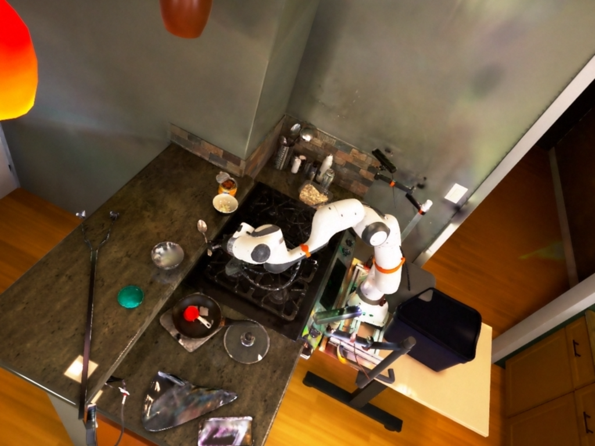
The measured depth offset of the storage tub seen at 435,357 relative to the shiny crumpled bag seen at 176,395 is 0.4 m.
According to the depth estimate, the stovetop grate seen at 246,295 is 1.8 m from the camera.
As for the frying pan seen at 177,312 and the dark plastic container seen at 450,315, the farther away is the dark plastic container.
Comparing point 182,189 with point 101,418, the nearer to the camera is point 101,418.
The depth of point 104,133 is 2.2 m.
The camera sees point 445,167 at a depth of 2.2 m.
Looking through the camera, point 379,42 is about 1.9 m away.
